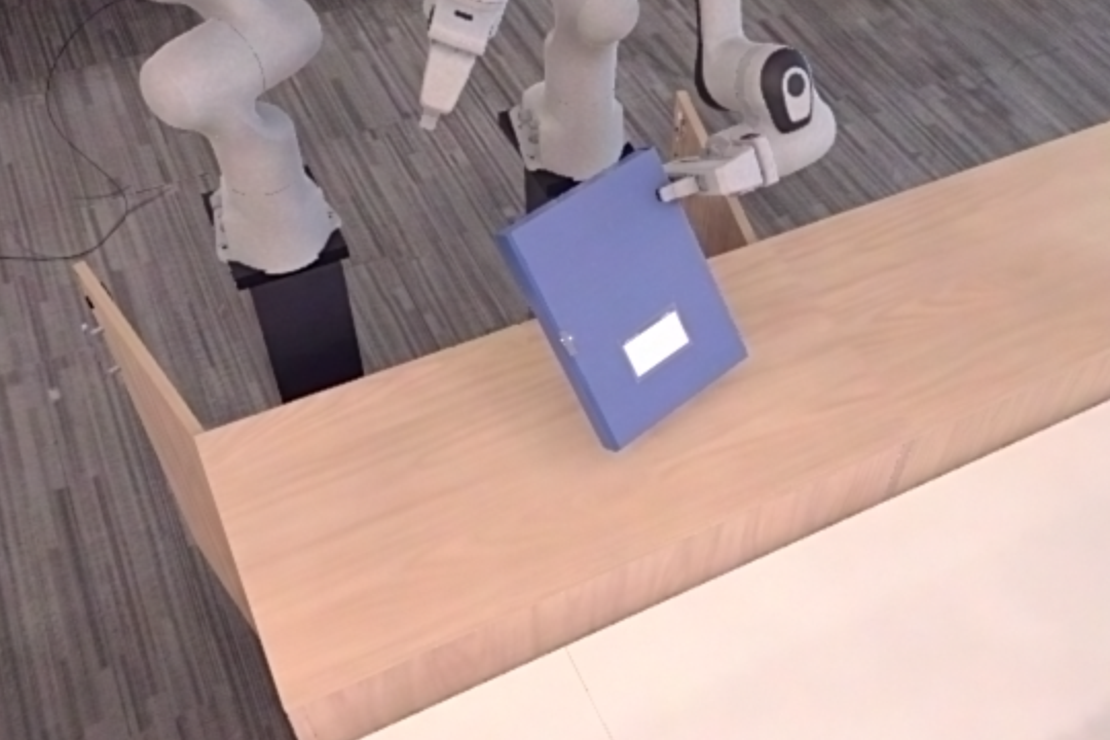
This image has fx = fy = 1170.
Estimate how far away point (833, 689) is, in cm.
153.4
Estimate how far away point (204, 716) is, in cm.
221.0
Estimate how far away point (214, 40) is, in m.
1.474
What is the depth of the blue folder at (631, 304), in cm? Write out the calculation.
Real size ≈ 31.9 cm
Edges: (572, 189), (683, 404)
Apparent size = √((683 - 572)² + (404 - 189)²) = 242 px
Distance = focal length · real size / apparent size = 1170 · 31.9 / 242 = 154.2 cm
